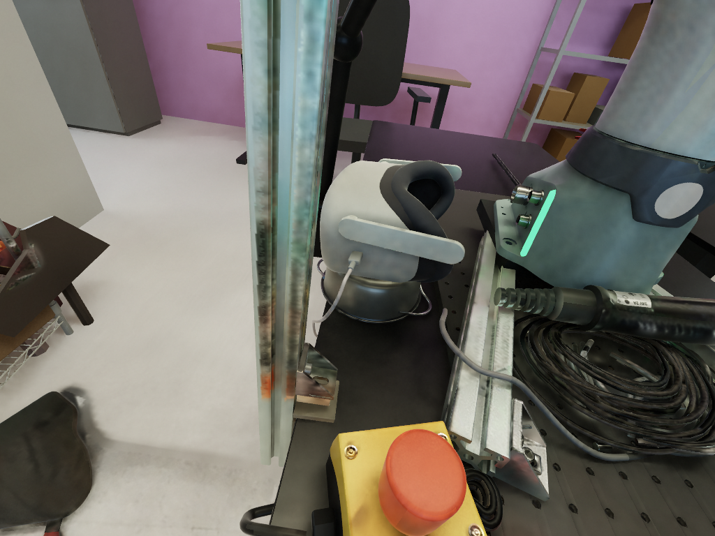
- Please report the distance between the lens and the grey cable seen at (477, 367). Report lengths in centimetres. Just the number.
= 23.8
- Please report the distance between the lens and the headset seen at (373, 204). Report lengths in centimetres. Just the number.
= 27.4
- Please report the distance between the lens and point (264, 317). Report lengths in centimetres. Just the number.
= 19.3
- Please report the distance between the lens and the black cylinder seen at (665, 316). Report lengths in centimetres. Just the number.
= 27.9
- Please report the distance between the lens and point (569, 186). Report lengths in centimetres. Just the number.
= 30.4
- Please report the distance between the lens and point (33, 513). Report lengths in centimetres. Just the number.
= 67.2
